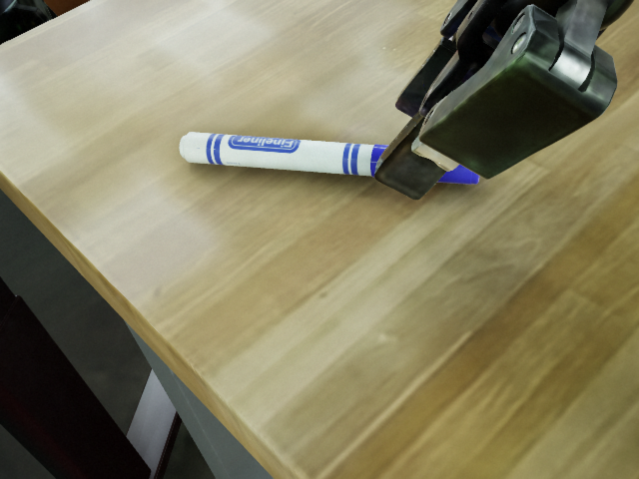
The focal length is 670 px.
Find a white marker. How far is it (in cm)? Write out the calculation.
Position in the image: (192, 144)
Endpoints: (179, 146), (370, 160)
Apparent size = sqrt((370 - 179)^2 + (160 - 146)^2) = 192 px
Real size: about 9.0 cm
Depth = focal length * real size / apparent size = 670 * 9.0 / 192 = 31.4 cm
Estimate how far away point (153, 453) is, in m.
0.960
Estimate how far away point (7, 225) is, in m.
1.483
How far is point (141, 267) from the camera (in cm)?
27.6
